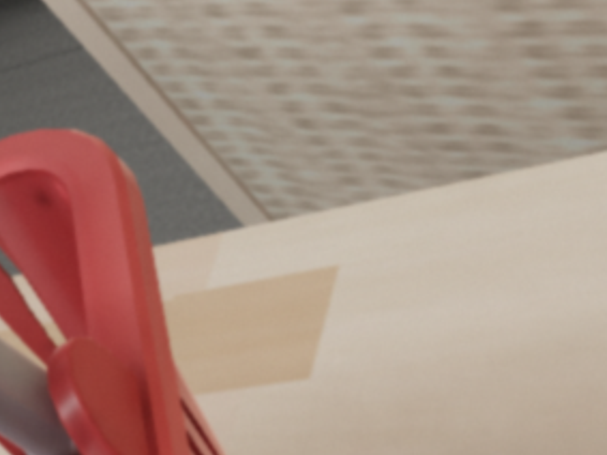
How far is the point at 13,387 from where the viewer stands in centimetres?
15.3

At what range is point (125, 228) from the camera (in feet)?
0.627

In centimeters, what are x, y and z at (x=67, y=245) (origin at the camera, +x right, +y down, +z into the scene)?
(-3.5, 0.3, 22.2)

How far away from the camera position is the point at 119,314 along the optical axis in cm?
18.0

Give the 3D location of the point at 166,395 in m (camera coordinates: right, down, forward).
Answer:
(-0.015, 0.019, 0.169)

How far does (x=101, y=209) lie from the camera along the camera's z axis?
19.6 centimetres

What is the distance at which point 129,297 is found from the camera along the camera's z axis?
0.181 metres

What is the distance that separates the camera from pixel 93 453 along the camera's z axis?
154 mm

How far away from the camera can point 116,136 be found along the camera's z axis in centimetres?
202.7

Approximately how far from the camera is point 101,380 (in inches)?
6.35

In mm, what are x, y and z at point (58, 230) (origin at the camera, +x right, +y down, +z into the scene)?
(-36, 0, 221)

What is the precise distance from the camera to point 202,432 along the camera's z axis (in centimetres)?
22.1
